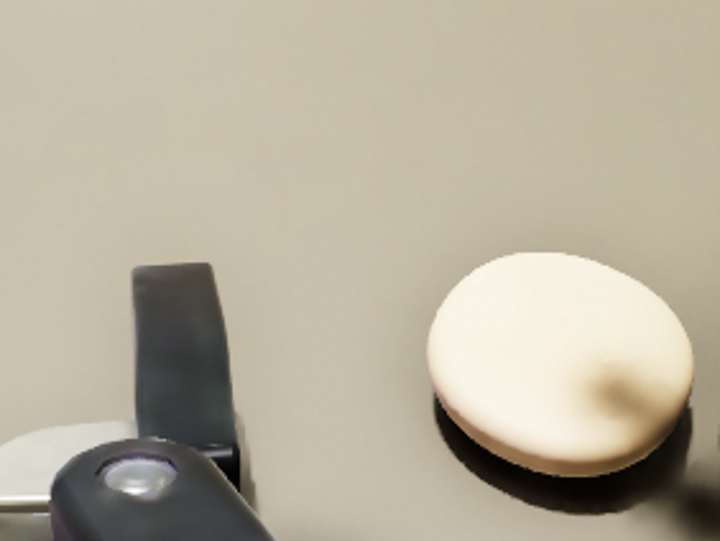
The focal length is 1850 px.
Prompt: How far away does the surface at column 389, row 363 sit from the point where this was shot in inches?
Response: Depth: 7.2 inches.

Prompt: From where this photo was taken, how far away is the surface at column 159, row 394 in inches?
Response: Maybe 5.5 inches.

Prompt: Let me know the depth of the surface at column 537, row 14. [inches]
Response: Looks like 8.5 inches.

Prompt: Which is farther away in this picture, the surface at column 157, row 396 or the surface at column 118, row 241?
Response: The surface at column 118, row 241, by depth.

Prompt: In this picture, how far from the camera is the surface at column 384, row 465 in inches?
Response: It's roughly 6.9 inches from the lens.

